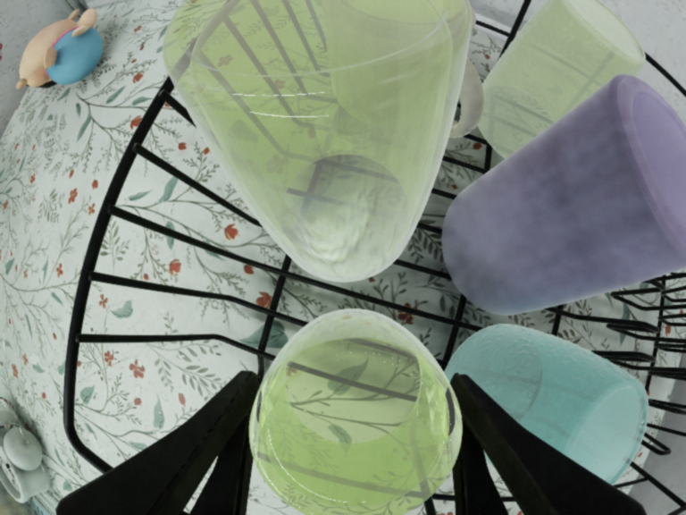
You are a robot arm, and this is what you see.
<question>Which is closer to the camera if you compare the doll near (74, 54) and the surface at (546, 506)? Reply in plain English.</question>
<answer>Between the doll near (74, 54) and the surface at (546, 506), the one more in the foreground is the surface at (546, 506).</answer>
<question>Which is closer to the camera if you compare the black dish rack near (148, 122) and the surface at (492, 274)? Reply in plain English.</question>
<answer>Between the black dish rack near (148, 122) and the surface at (492, 274), the one more in the foreground is the black dish rack near (148, 122).</answer>
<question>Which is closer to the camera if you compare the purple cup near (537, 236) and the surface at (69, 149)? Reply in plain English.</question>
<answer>Between the purple cup near (537, 236) and the surface at (69, 149), the one more in the foreground is the purple cup near (537, 236).</answer>
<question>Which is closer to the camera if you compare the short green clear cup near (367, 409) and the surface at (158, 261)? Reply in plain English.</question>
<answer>Between the short green clear cup near (367, 409) and the surface at (158, 261), the one more in the foreground is the short green clear cup near (367, 409).</answer>
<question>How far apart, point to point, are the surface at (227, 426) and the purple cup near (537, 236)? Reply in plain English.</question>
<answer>The real-world distance between the surface at (227, 426) and the purple cup near (537, 236) is approximately 0.114 m.</answer>
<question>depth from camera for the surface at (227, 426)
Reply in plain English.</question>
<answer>In this image, the depth of the surface at (227, 426) is roughly 0.068 m.</answer>
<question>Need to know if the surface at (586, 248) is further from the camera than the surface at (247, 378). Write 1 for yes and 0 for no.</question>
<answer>0</answer>
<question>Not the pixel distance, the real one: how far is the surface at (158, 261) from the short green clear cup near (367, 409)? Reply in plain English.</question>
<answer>The straight-line distance between the surface at (158, 261) and the short green clear cup near (367, 409) is 0.204 m.</answer>
